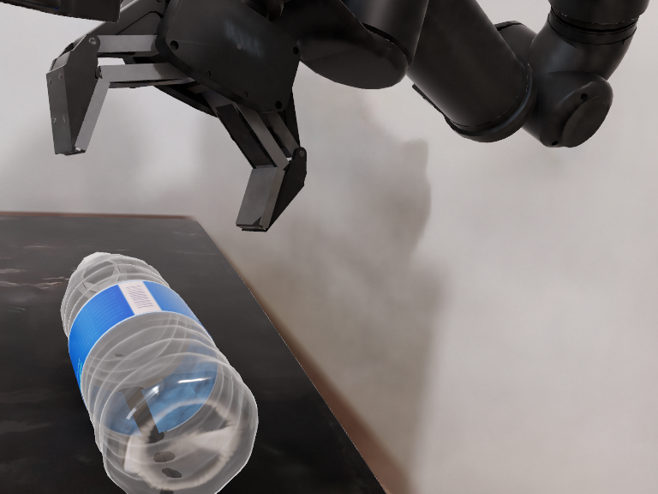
Operator: How far from the camera would you say point (277, 141) is in cm?
Robot: 40.9
Operator: Which is closer to where the photo was taken from, the clear water bottle seen at (176, 444) or point (266, 21)?
Robot: clear water bottle seen at (176, 444)
Operator: Give me the depth of point (499, 93). Use cm.
Robot: 54.8
Operator: What is the depth value of point (132, 23) in cm?
Robot: 34.6
Operator: I want to know how far point (622, 8) is from the camera. Use cm.
Robot: 55.2
Operator: From where this photo was taken, how far away is point (602, 6) in cm?
Robot: 55.1
